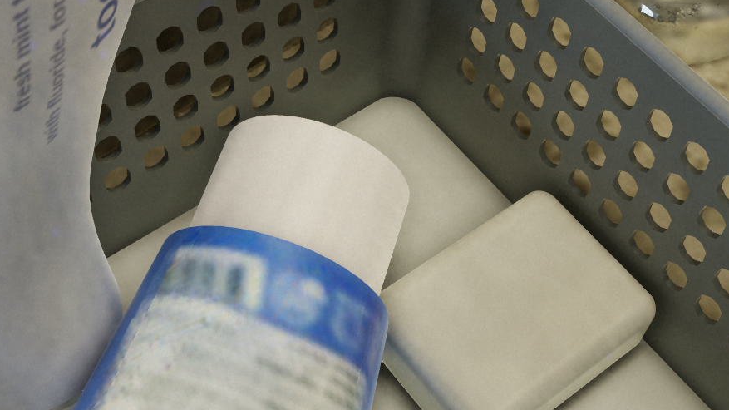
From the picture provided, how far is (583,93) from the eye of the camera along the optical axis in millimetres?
258

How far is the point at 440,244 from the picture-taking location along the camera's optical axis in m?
0.23

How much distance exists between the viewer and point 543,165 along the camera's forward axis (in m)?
0.22

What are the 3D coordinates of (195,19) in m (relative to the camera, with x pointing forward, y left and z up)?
(0.200, 0.030, 0.033)

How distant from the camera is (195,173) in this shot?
8.91 inches

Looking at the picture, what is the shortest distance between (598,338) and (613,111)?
0.137 feet

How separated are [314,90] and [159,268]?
6.3 centimetres

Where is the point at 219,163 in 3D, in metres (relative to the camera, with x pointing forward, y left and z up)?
(0.203, 0.026, 0.008)

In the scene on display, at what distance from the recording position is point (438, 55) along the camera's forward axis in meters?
0.24

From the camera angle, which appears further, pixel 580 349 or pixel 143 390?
pixel 580 349

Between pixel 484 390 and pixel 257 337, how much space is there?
45 mm

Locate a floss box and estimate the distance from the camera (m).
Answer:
(549, 328), 0.204 m

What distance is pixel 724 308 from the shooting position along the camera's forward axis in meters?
0.20

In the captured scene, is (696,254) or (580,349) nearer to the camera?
(580,349)

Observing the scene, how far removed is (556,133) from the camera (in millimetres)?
216

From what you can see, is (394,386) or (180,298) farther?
(394,386)

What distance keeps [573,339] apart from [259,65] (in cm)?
10.1

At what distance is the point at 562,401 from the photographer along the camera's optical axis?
209 mm
